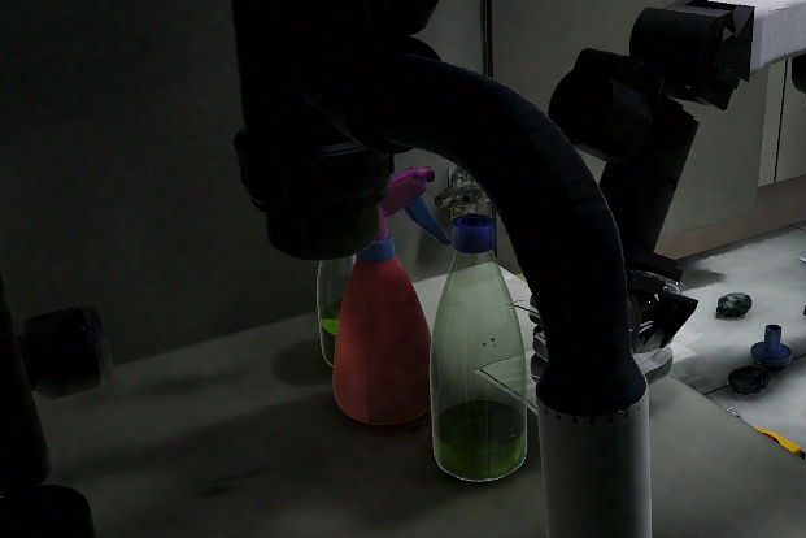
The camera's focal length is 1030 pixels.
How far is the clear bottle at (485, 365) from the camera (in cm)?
73.0
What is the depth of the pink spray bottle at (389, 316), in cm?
80.7
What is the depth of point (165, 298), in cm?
93.1
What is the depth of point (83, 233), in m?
0.871
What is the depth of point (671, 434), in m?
0.811
